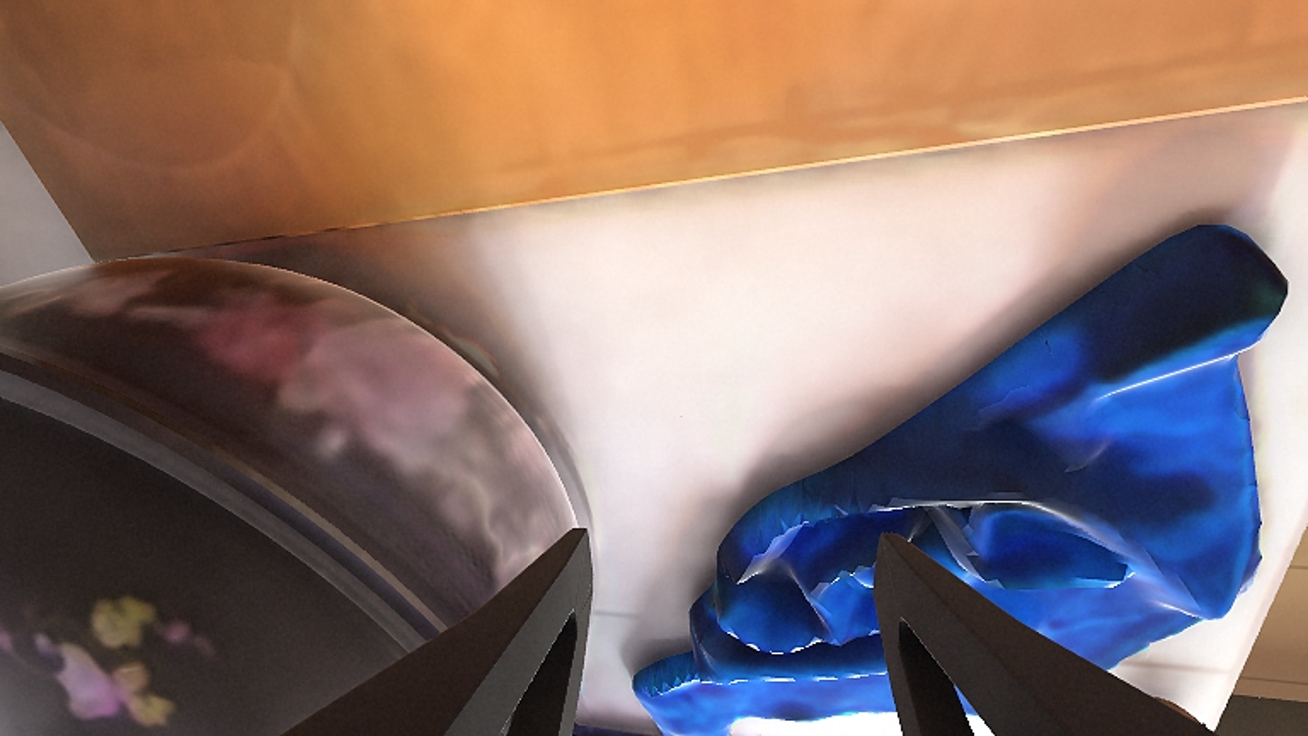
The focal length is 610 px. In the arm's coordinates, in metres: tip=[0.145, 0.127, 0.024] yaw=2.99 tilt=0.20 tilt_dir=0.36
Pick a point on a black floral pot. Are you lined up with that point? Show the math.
Black floral pot: pixel (259, 397)
Going straight down, the gripper lands at: (775, 306)
Gap right in the picture ≈ -0.123 m
Gap up in the picture ≈ 0.009 m, ignoring height (the point only appears below the landing spot because of the viewpoint)
Picture right, in the arm's axes = (cos(yaw), sin(yaw)) = (cos(2.99), sin(2.99)) = (-0.989, 0.151)
Picture up, in the arm's axes = (-sin(yaw), cos(yaw)) = (-0.151, -0.989)
Move = gap right × picture right + gap up × picture up = -0.123 × (-0.989, 0.151) + 0.009 × (-0.151, -0.989) = (0.120, -0.027) m
Target = tip + move = (0.145, 0.127) + (0.120, -0.027) = (0.265, 0.100) m
Length of the move = √(0.120² + (-0.027)²) = 0.123 m
Lined up (within 0.02 m)? 0.123 ≥ 0.02, so no
